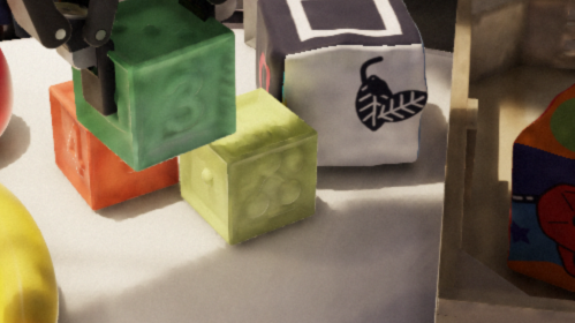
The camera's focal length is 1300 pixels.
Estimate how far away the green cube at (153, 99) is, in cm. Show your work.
Actual span: about 7.4 cm
Edge pixels: (114, 152), (214, 18)
Apparent span = sqrt((214 - 114)^2 + (152 - 18)^2) = 167 px
Distance from the camera = focal length * actual span / apparent span = 1300 * 7.4 / 167 = 57.6 cm
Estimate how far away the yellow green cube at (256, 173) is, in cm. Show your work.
Actual span: about 7.4 cm
Edge pixels: (209, 224), (306, 122)
Apparent span = sqrt((306 - 209)^2 + (224 - 122)^2) = 141 px
Distance from the camera = focal length * actual span / apparent span = 1300 * 7.4 / 141 = 68.2 cm
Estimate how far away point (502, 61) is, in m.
0.793
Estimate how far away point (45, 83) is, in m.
0.825
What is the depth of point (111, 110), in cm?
56.4
